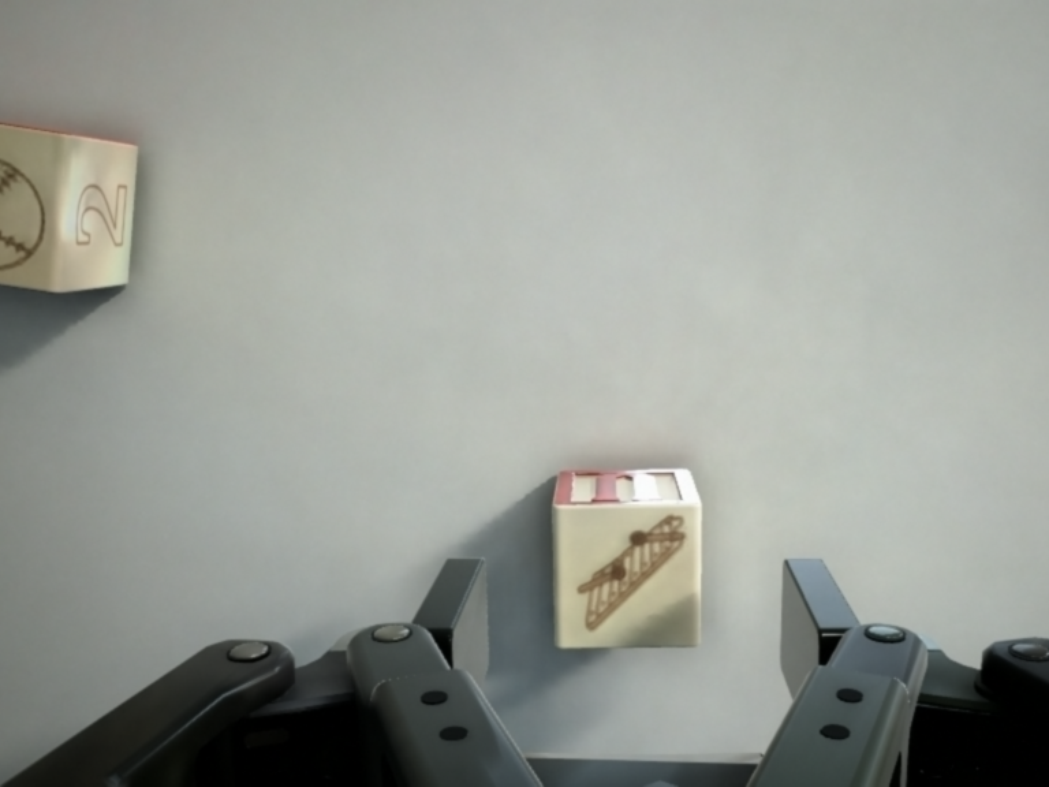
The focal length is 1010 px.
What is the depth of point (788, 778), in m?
0.10
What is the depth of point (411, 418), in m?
0.23
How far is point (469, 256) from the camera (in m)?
0.22
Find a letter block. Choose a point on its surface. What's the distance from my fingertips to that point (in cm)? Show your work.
Where the fingertips would meet: at (633, 602), depth ~ 19.3 cm
Letter block: at (649, 590), depth ~ 20.5 cm
Ahead = object depth - fingertip depth = 20.5 - 19.3 = 1.2 cm
Right of the fingertips ~ 0.3 cm
Down from the fingertips ~ 0.0 cm
Straight-line distance = sqrt(ahead**2 + right**2 + down**2) = sqrt(1.2**2 + 0.3**2 + 0.0**2) = 1.2 cm
